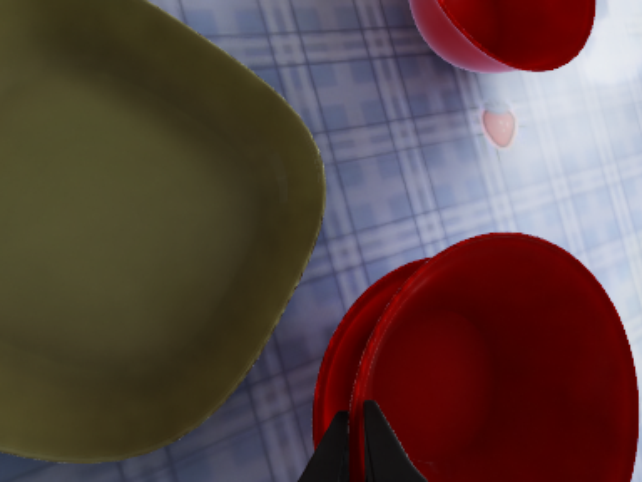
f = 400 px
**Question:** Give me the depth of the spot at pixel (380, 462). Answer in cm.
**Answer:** About 7.1 centimeters.

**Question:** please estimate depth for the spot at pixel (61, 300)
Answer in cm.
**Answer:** About 15.4 centimeters.

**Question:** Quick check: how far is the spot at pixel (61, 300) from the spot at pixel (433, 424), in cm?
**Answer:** About 14.7 centimeters.

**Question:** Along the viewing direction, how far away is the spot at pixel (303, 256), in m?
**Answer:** About 0.156 meters.

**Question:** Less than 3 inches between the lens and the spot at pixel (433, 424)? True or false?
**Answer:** False.

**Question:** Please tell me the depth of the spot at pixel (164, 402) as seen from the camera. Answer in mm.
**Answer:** About 150 millimeters.

